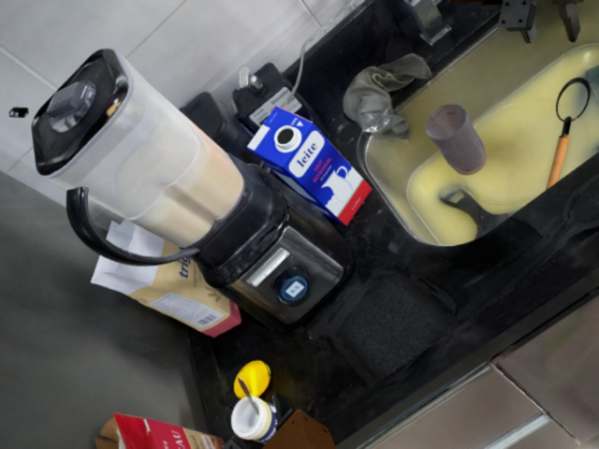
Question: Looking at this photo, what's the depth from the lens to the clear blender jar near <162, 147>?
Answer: I'd say 56.3 centimetres.

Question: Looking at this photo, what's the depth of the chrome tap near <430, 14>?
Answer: I'd say 88.5 centimetres.

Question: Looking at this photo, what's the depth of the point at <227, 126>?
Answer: I'd say 86.8 centimetres.

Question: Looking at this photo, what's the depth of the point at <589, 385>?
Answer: I'd say 86.5 centimetres.

